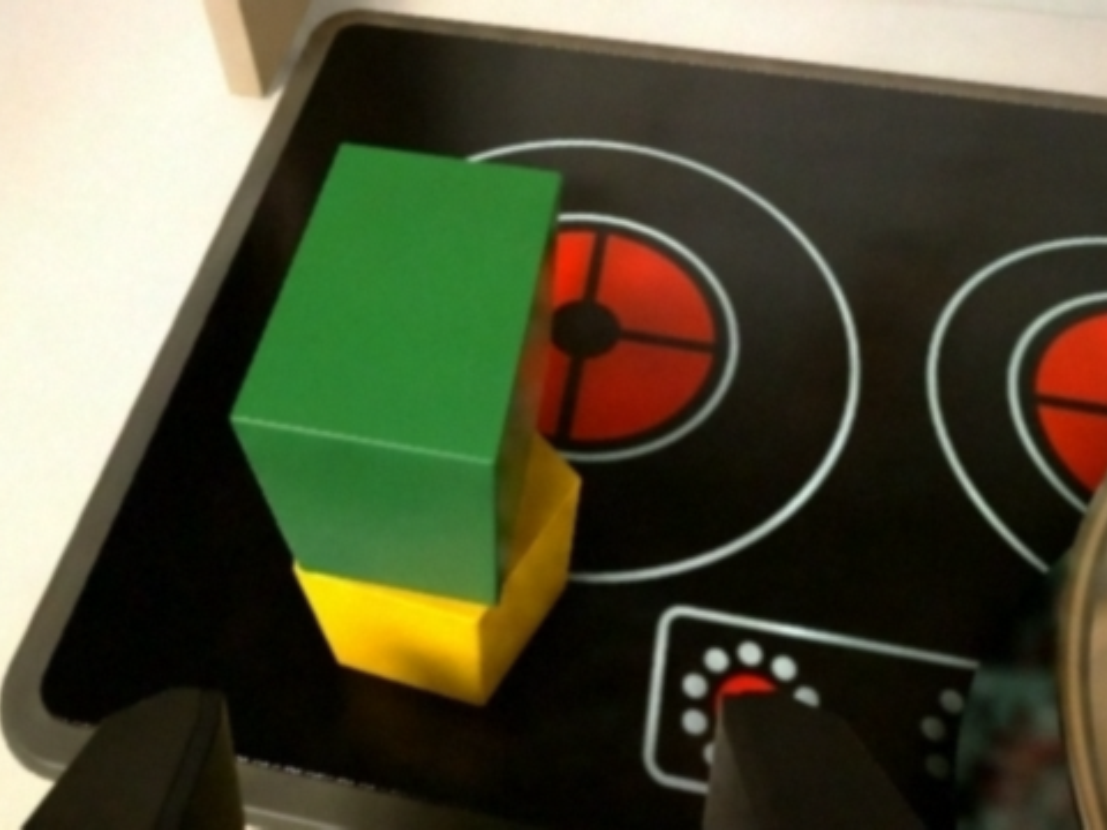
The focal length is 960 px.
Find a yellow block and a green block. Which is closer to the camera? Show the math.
Yellow block: pixel (386, 632), depth ≈ 13.2 cm
Green block: pixel (460, 300), depth ≈ 9.8 cm
Comparison: 9.8 < 13.2
Closer to the camera: green block
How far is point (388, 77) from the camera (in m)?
0.231
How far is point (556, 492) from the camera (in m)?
0.127
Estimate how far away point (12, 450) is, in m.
0.182
